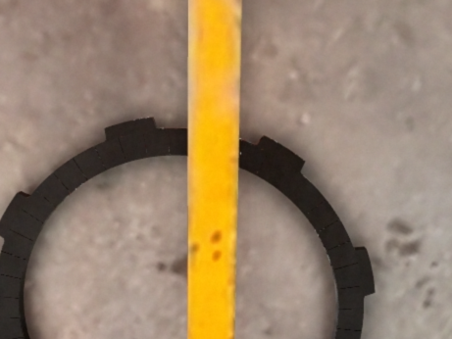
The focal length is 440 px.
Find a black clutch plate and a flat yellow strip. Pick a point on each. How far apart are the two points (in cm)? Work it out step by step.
Black clutch plate: pixel (8, 300), depth: about 13.6 cm
Flat yellow strip: pixel (218, 217), depth: about 10.0 cm
Gap across the image: about 7.2 cm
Depth gap = 13.6 - 10.0 = 3.6 cm
Total distance = sqrt(gap across the image^2 + depth gap^2) = sqrt(7.2^2 + 3.6^2) = 8.0 cm
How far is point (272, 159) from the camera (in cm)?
12.8
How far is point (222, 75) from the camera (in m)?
0.095
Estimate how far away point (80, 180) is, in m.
0.130
